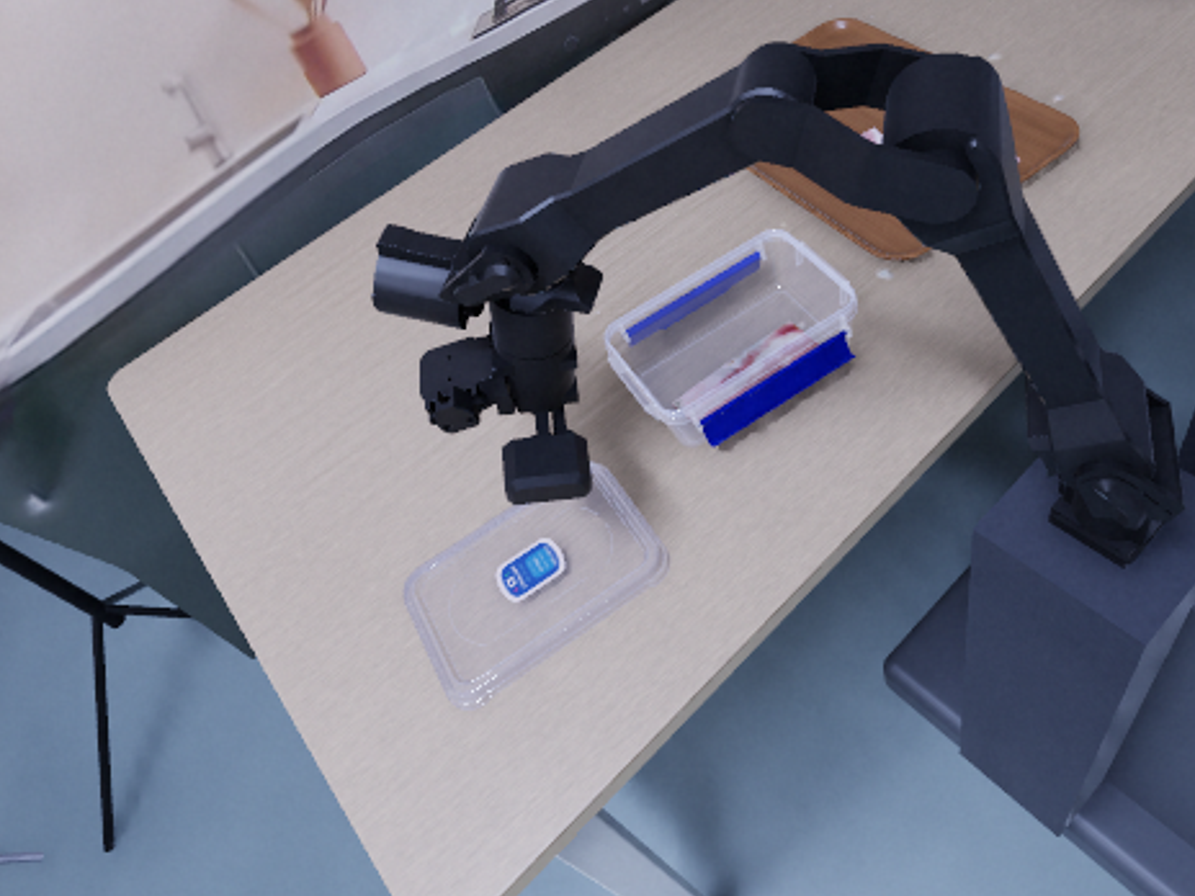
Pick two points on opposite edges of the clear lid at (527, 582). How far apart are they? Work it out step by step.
Physical span: about 20.4 cm
Edge pixels: (427, 652), (635, 507)
Span in pixels = sqrt((635 - 427)^2 + (652 - 507)^2) = 254 px
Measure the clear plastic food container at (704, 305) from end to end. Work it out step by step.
Physical span: about 21.3 cm
Edge pixels: (639, 400), (839, 272)
Span in pixels = sqrt((839 - 639)^2 + (400 - 272)^2) = 237 px
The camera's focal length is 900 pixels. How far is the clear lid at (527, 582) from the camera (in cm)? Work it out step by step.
Depth = focal length * physical span / span in pixels = 900 * 20.4 / 254 = 72.3 cm
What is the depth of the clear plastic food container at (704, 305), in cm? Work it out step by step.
Depth = focal length * physical span / span in pixels = 900 * 21.3 / 237 = 80.9 cm
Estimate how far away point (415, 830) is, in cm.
65.5
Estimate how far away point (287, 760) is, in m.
1.519
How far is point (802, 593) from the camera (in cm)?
71.2
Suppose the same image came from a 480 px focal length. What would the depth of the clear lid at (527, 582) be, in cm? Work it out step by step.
Depth = focal length * physical span / span in pixels = 480 * 20.4 / 254 = 38.6 cm
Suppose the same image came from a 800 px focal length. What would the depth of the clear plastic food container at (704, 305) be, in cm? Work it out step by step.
Depth = focal length * physical span / span in pixels = 800 * 21.3 / 237 = 71.9 cm
